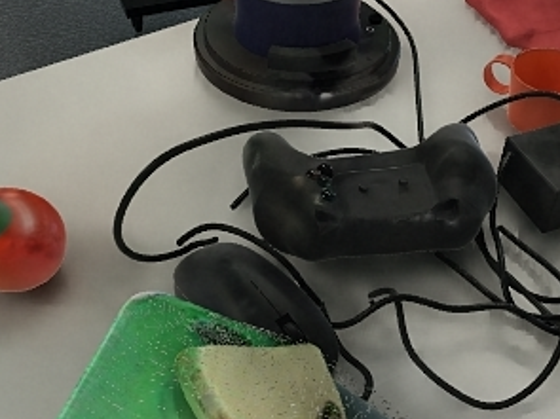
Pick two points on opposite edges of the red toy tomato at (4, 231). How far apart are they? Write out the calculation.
Physical size ≈ 5.7 cm
Opposite edges: (4, 187), (4, 291)
Size in pixels = 291 - 187 = 104 px
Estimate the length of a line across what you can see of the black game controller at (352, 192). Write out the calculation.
Physical size ≈ 13.9 cm
Opposite edges: (250, 197), (496, 187)
Size in pixels = √((496 - 250)² + (197 - 187)²) = 246 px
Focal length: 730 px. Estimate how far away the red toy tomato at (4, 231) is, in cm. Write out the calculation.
Depth = focal length × physical size / size in pixels = 730 × 5.7 / 104 = 40.0 cm
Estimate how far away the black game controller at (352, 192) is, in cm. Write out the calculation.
Depth = focal length × physical size / size in pixels = 730 × 13.9 / 246 = 41.2 cm
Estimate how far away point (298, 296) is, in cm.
36.1
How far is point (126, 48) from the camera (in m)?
0.57
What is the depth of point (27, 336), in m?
0.39
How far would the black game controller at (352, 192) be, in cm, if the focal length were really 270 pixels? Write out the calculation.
Depth = focal length × physical size / size in pixels = 270 × 13.9 / 246 = 15.3 cm
